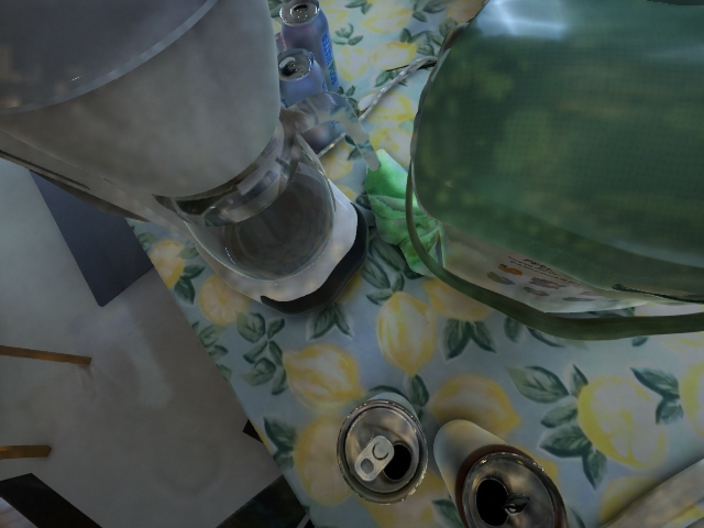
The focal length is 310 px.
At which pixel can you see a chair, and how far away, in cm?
(55, 355), 116.3 cm

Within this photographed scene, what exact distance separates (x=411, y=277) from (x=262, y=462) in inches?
38.14

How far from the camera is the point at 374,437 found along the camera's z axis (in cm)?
19.6

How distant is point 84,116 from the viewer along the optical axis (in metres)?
0.123

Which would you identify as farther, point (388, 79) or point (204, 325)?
point (388, 79)

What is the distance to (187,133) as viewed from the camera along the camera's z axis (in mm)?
149

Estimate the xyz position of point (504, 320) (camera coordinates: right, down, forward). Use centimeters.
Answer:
(17.2, 6.4, 35.2)

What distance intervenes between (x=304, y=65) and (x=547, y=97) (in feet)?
1.005

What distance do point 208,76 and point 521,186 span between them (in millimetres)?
158

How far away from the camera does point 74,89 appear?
0.111m

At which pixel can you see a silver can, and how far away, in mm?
(385, 461), 189 mm

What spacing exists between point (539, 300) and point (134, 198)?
1.199 ft

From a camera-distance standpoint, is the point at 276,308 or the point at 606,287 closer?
the point at 606,287

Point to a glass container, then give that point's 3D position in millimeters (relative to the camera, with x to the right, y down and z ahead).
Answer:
[273,235], at (-67, -24, 267)

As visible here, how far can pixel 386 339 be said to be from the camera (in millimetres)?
364

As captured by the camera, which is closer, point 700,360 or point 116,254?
point 700,360

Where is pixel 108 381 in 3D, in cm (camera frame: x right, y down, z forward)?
(-93.5, 45.0, 119.5)

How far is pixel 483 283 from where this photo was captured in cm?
31.9

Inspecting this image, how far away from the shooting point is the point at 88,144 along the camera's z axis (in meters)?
0.137

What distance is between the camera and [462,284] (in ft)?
0.907
